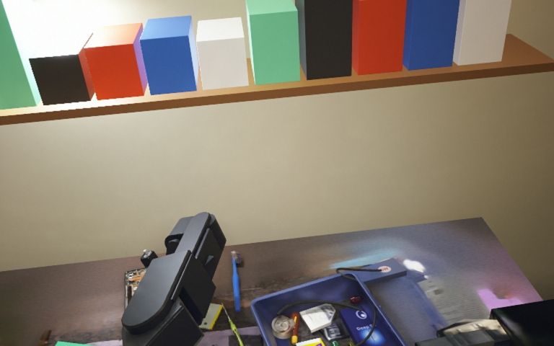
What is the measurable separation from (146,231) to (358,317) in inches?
22.95

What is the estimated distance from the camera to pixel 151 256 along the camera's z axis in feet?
3.667

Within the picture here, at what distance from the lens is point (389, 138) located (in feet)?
4.204

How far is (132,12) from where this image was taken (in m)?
1.065

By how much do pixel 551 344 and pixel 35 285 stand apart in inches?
45.61

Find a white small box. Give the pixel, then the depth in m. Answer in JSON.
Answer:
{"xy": [320, 320], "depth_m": 1.119}

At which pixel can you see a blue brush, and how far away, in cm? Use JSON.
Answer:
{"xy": [237, 309], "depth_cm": 117.0}

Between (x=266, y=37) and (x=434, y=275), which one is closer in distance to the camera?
(x=266, y=37)

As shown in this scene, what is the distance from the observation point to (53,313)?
1.209 meters

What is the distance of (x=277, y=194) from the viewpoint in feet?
4.375

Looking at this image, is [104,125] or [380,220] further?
[380,220]

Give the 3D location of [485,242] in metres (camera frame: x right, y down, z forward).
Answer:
(0.531, 0.177, 1.329)

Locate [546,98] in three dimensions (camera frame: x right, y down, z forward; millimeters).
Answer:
(653, -181, 1267)

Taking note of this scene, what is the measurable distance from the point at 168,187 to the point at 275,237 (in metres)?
0.320

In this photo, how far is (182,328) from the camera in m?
0.787

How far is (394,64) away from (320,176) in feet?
1.299

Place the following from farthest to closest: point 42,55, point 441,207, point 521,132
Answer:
point 441,207, point 521,132, point 42,55

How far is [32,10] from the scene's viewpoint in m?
1.008

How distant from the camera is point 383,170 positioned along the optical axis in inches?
52.27

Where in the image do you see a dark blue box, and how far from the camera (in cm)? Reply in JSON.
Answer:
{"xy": [356, 325], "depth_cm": 109.8}
